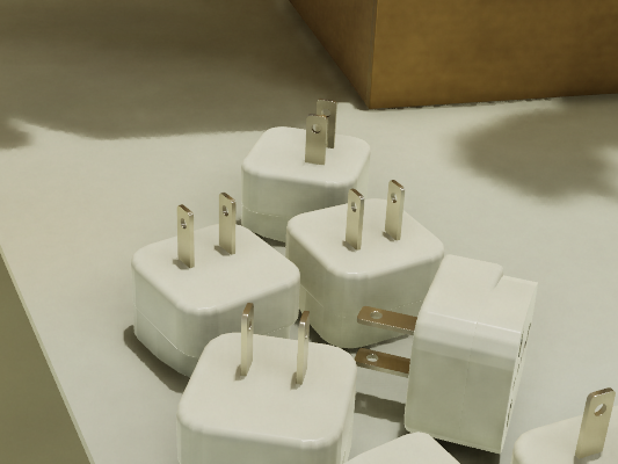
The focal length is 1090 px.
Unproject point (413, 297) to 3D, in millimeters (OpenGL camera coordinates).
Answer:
(28, -18, -294)

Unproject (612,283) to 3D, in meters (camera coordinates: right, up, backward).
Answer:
(0.092, -0.016, -0.328)

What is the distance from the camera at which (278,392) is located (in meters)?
0.237

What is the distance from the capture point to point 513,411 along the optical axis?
10.75 inches

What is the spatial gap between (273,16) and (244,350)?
1.047ft

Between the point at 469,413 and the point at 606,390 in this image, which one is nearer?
the point at 606,390

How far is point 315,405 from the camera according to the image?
23.4 cm

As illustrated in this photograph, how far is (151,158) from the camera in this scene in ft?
1.276

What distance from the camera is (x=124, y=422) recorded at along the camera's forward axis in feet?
0.863

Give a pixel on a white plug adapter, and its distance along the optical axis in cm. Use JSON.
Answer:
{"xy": [481, 359], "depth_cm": 24.1}

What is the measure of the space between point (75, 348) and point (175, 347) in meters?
0.032

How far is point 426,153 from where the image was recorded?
15.82 inches

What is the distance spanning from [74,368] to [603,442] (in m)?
0.134

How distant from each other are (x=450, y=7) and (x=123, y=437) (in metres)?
0.233

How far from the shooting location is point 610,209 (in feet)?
1.213

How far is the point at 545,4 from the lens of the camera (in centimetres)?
42.9

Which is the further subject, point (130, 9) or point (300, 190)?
point (130, 9)

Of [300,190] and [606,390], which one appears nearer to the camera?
[606,390]
